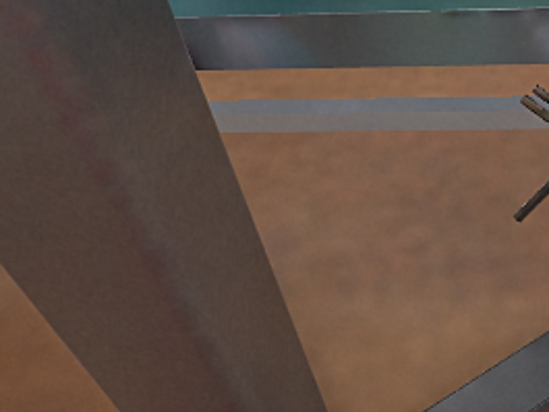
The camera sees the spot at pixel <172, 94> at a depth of 420mm.
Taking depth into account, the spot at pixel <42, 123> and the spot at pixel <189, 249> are 114mm apart.
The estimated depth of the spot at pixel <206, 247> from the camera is 463mm.
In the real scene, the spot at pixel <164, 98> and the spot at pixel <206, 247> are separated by 98mm, point to point.
